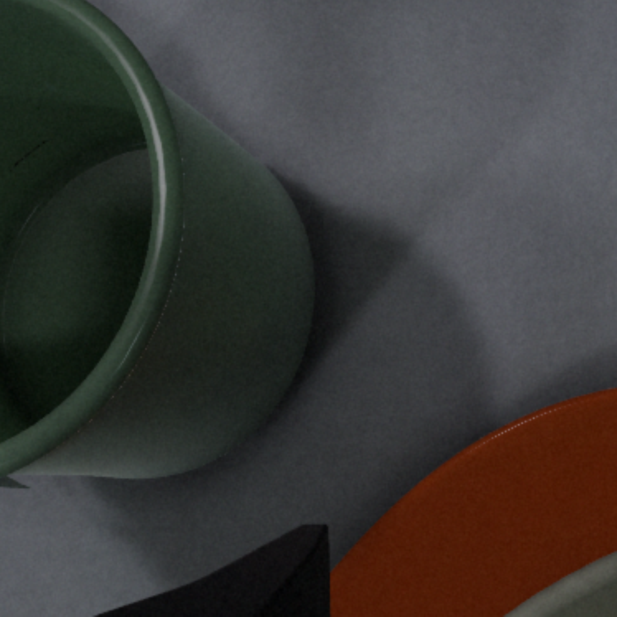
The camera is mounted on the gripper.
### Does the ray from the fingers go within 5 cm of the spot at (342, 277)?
yes

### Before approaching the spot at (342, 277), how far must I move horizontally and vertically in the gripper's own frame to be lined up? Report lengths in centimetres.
left: 2.1 cm and down: 1.3 cm

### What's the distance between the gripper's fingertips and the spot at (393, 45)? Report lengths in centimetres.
approx. 17.0 cm

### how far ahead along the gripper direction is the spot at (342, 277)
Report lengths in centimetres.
approx. 14.4 cm

